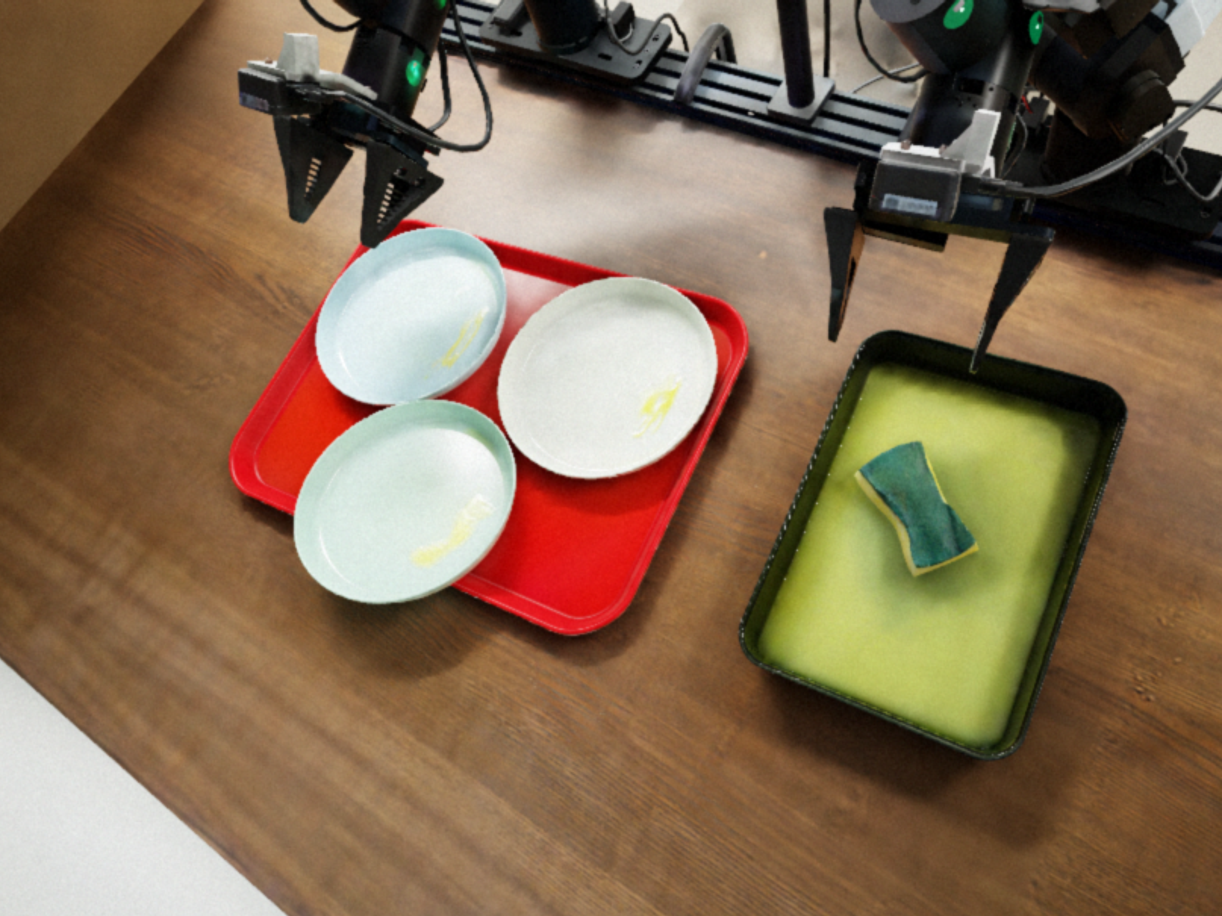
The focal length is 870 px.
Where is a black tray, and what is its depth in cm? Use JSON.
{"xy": [851, 577], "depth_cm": 61.1}
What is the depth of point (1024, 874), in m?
0.528
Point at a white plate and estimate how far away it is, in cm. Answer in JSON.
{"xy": [565, 379], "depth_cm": 73.7}
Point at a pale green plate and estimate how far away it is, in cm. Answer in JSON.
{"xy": [394, 473], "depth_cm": 73.2}
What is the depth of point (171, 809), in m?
0.676
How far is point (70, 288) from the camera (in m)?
0.939
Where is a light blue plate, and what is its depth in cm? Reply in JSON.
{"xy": [402, 335], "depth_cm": 79.7}
